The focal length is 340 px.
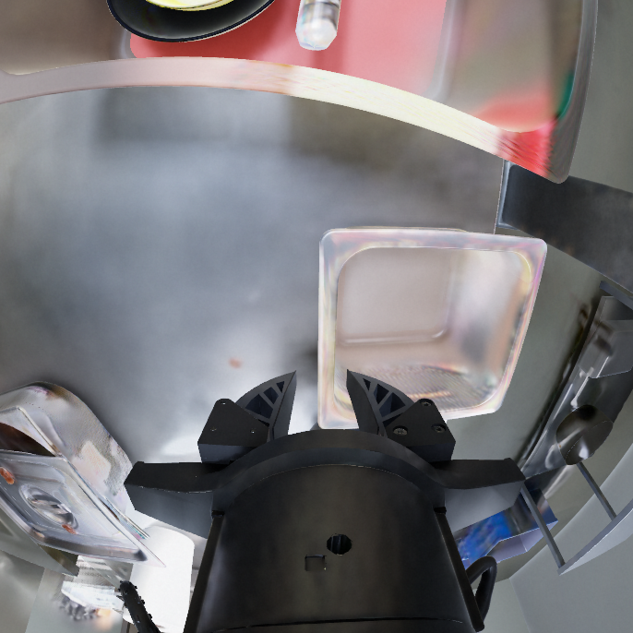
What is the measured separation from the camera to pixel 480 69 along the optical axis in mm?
200

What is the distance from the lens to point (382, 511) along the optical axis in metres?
0.070

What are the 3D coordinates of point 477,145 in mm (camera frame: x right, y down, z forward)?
(78, -83, 140)

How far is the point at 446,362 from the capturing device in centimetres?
33.4

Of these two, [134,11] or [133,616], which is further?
[134,11]

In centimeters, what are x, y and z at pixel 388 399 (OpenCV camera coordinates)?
(3.5, 3.9, 15.9)

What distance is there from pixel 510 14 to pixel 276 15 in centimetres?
18.7

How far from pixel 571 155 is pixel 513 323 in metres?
0.145

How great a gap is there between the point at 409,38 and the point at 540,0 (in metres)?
0.125

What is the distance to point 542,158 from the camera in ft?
0.472

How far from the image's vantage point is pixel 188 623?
0.055 metres

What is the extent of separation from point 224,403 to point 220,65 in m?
0.145

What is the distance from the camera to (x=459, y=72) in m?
0.227

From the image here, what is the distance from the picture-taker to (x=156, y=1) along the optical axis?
0.497 ft

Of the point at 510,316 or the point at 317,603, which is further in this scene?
the point at 510,316

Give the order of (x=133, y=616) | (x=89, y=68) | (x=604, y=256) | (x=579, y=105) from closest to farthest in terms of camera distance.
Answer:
(x=133, y=616), (x=89, y=68), (x=579, y=105), (x=604, y=256)

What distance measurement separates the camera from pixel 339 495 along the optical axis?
0.074 metres
